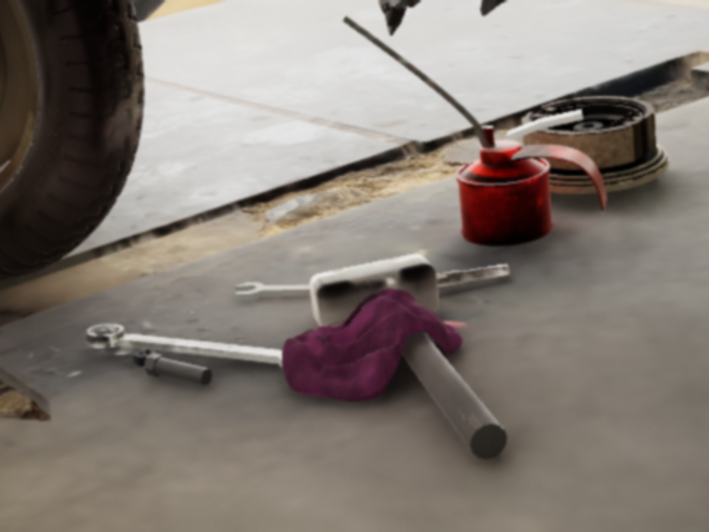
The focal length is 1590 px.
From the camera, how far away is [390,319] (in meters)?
1.18

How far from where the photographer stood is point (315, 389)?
1165 mm

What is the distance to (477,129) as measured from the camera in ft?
4.69

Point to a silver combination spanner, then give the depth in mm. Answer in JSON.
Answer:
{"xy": [112, 334], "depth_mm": 1276}

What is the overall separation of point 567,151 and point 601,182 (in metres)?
0.05

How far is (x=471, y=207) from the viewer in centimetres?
142.4

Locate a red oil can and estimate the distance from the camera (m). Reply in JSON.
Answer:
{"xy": [502, 197], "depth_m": 1.406}

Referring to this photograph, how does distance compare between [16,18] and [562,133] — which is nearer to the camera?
[16,18]

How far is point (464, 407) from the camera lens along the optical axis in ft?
3.51

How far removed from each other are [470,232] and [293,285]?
17.7 cm

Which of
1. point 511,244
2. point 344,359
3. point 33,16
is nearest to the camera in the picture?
point 344,359

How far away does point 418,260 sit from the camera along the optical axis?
128.6 centimetres

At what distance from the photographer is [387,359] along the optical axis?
115.3 centimetres

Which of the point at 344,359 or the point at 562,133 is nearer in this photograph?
the point at 344,359

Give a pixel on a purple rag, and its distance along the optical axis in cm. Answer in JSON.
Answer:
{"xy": [361, 361], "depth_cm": 116.3}

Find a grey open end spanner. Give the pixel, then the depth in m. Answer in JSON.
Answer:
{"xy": [300, 290], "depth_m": 1.361}

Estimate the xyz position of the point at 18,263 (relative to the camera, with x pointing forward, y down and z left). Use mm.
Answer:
(1423, -2, 301)

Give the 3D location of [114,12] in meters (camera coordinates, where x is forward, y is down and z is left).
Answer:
(1.313, -0.209, 0.198)

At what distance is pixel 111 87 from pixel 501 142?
359mm

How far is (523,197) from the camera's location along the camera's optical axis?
140.9 cm

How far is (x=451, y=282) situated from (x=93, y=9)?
0.37 m
